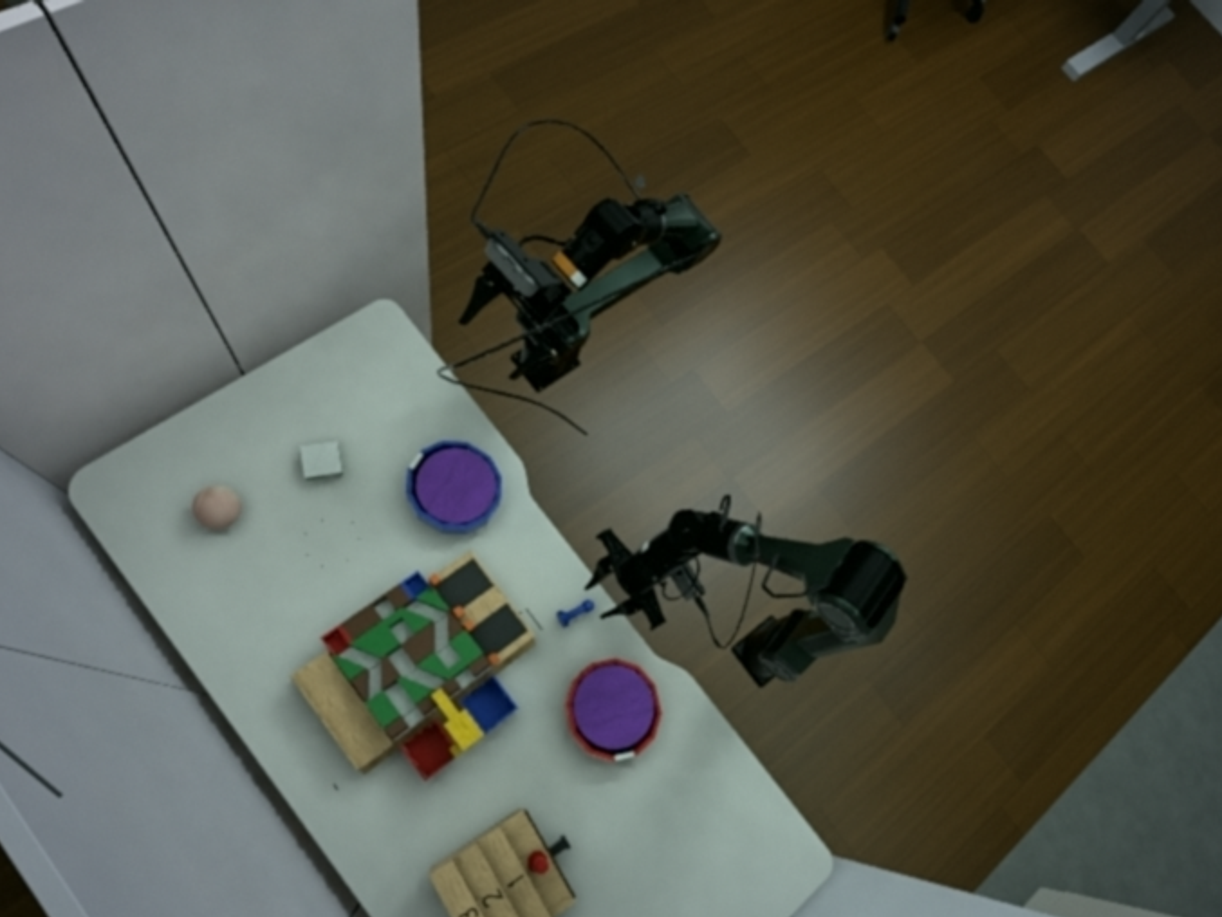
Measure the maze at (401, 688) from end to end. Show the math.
Real size ≈ 31.8 cm
Endpoints: (334, 736), (515, 608)
Size in pixels = √((515 - 334)² + (736 - 608)²) = 222 px
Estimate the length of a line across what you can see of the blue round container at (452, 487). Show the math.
Real size ≈ 15.1 cm
Endpoints: (406, 487), (501, 487)
Size in pixels = 501 - 406 = 95 px
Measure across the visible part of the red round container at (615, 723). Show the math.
Real size ≈ 15.1 cm
Endpoints: (601, 661), (623, 757)
Size in pixels = √((623 - 601)² + (757 - 661)²) = 98 px
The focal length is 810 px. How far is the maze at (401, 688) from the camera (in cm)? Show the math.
Distance = focal length × real size / size in pixels = 810 × 31.8 / 222 = 116.0 cm
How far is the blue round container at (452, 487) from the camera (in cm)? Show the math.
Distance = focal length × real size / size in pixels = 810 × 15.1 / 95 = 128.7 cm
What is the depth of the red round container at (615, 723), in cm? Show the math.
Distance = focal length × real size / size in pixels = 810 × 15.1 / 98 = 124.8 cm
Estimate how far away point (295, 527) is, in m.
1.274
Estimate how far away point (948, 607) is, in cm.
227.1
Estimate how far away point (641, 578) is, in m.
1.160
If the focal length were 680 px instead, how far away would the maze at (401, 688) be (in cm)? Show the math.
Distance = focal length × real size / size in pixels = 680 × 31.8 / 222 = 97.4 cm
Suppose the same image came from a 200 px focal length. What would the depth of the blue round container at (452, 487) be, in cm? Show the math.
Distance = focal length × real size / size in pixels = 200 × 15.1 / 95 = 31.8 cm
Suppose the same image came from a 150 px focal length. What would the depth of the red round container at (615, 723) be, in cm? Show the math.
Distance = focal length × real size / size in pixels = 150 × 15.1 / 98 = 23.1 cm
